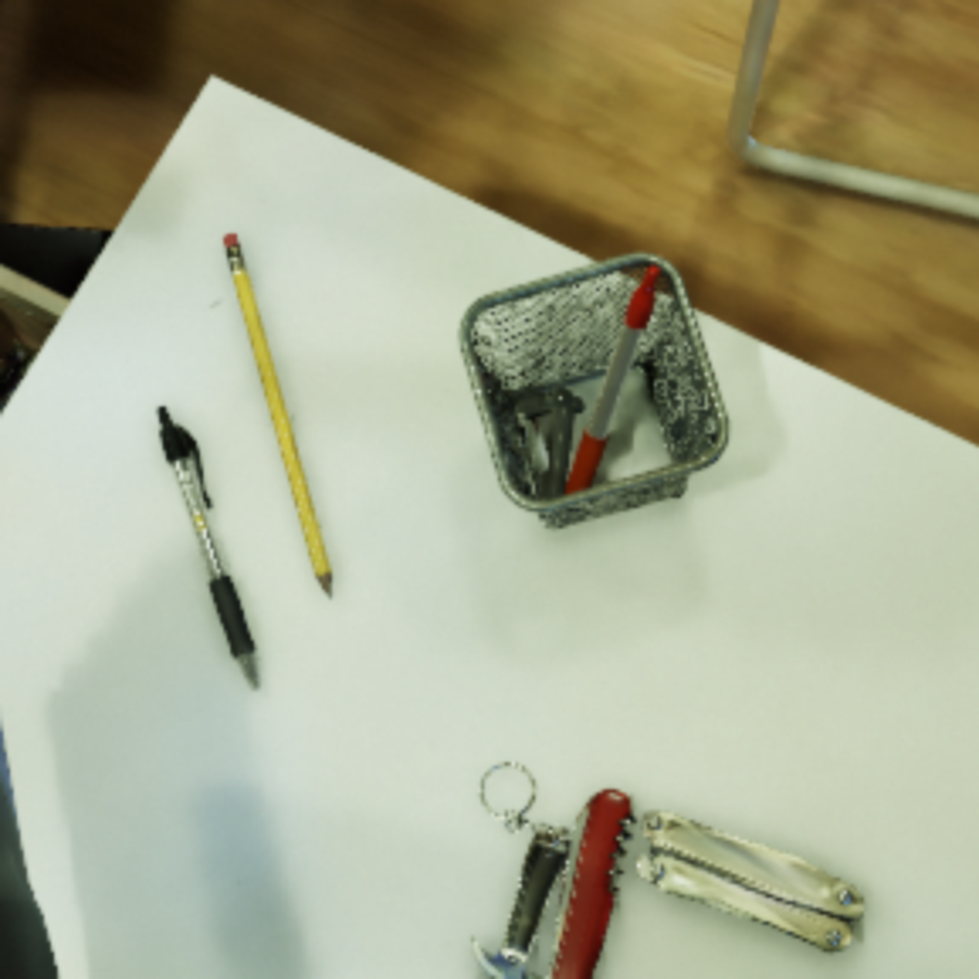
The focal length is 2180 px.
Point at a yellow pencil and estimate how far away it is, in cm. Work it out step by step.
Location: (303, 489)
Opposite edges: (227, 233), (331, 598)
Size in the image = √((331 - 227)² + (598 - 233)²) = 380 px
Real size ≈ 18.8 cm
Distance from the camera = focal length × real size / size in the image = 2180 × 18.8 / 380 = 107.9 cm
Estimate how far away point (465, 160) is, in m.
1.872
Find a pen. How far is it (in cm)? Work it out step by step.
Location: (232, 614)
Opposite edges: (159, 399), (257, 665)
Size in the image = √((257 - 159)² + (665 - 399)²) = 283 px
Real size ≈ 13.6 cm
Distance from the camera = focal length × real size / size in the image = 2180 × 13.6 / 283 = 104.8 cm
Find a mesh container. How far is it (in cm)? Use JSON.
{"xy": [628, 462], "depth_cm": 101.5}
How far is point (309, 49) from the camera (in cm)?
192.5
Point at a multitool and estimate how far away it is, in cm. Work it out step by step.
Location: (784, 906)
Opposite edges: (650, 842), (853, 919)
Size in the image = √((853 - 650)² + (919 - 842)²) = 217 px
Real size ≈ 9.0 cm
Distance from the camera = focal length × real size / size in the image = 2180 × 9.0 / 217 = 90.4 cm
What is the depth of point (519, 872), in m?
0.964
